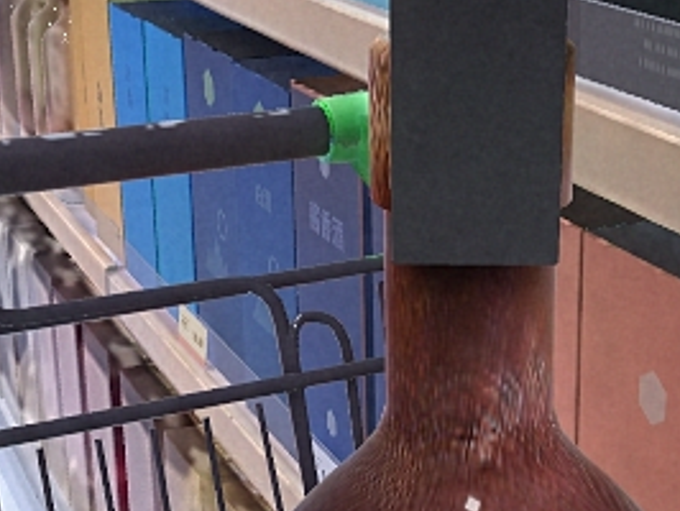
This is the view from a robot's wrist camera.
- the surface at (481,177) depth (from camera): 8.7 inches.
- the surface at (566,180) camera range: 9.4 inches.
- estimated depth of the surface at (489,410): 9.5 inches.
